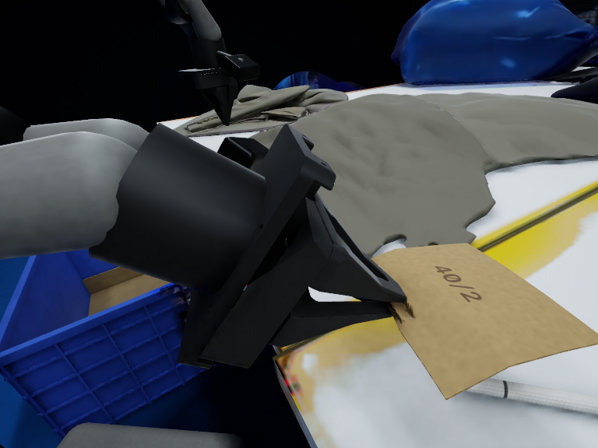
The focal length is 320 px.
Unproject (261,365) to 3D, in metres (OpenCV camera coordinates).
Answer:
(-0.130, 0.517, 1.200)

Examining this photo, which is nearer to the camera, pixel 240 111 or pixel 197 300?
pixel 197 300

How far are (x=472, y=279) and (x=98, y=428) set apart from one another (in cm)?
104.8

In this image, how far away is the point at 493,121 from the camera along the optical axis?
0.55 metres

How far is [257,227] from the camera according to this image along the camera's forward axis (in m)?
0.12

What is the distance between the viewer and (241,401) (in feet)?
3.58

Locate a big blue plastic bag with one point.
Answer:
(444,43)

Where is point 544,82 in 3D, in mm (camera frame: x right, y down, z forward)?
(1007, -579, 1204)

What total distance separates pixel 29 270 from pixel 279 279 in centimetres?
138.6

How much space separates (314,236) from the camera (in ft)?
0.40

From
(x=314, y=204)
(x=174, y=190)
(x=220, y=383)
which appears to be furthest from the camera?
(x=220, y=383)

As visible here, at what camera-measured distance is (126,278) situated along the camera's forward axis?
5.687 ft

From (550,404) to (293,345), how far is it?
18.5cm

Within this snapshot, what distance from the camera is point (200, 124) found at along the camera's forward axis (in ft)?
3.15

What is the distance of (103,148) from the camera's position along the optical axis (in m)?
0.11

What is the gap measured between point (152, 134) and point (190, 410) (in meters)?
1.21

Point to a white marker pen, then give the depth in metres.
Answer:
(512, 392), 0.197 metres

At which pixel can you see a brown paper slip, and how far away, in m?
(462,327), 0.153 m

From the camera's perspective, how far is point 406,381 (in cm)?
22.6
